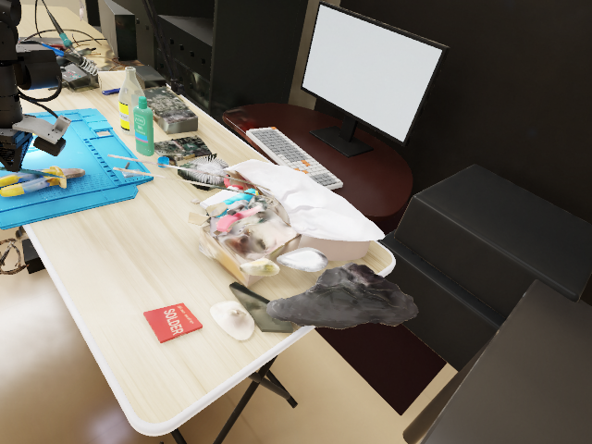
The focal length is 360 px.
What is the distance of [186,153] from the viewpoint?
94.4cm

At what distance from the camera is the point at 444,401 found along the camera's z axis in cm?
103.3

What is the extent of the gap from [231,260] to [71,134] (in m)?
0.603

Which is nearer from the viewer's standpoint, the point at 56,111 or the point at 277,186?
the point at 277,186

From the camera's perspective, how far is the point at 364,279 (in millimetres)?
679

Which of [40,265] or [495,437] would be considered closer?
[495,437]

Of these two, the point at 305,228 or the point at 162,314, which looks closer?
the point at 162,314

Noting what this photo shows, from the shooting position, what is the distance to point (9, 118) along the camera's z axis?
0.623 metres

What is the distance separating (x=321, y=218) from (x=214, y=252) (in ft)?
0.723

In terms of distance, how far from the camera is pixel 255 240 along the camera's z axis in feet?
2.222

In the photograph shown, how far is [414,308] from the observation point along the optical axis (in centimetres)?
66.2

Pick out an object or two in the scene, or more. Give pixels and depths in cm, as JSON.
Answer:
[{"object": "circuit board", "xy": [176, 153], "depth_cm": 93.9}, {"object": "black bag", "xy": [367, 302], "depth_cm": 62.8}]

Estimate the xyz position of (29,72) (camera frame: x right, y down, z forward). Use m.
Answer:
(-0.462, -0.259, 0.621)

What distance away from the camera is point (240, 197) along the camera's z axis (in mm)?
771

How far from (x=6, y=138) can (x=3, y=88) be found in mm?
81

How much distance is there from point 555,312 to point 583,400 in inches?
7.75

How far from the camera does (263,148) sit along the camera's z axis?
126.0cm

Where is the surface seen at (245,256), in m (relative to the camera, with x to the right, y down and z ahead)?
(-0.089, 0.061, 0.631)
